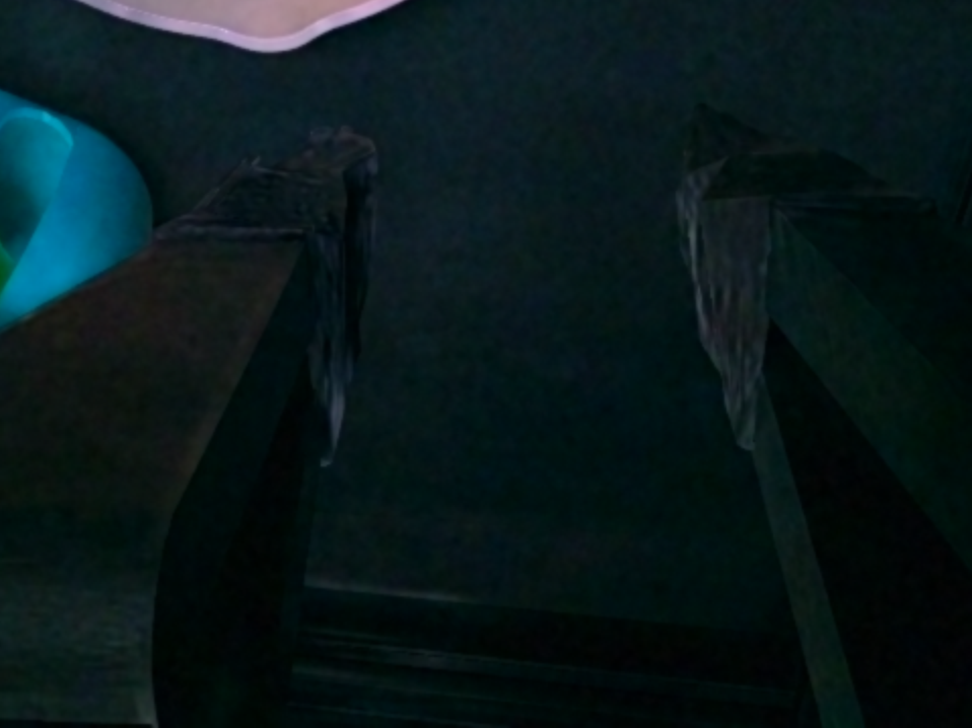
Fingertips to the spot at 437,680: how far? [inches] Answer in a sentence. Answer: The distance separating the spot at 437,680 from the fingertips is 12.0 inches.
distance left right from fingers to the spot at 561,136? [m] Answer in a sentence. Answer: Compared with the fingertips, the spot at 561,136 sits off to the side by 0.020 meters right.
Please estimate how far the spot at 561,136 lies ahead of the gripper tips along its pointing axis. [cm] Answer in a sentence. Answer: Along the gripper's pointing direction, the spot at 561,136 lies ahead of the fingertips by 14.2 centimeters.
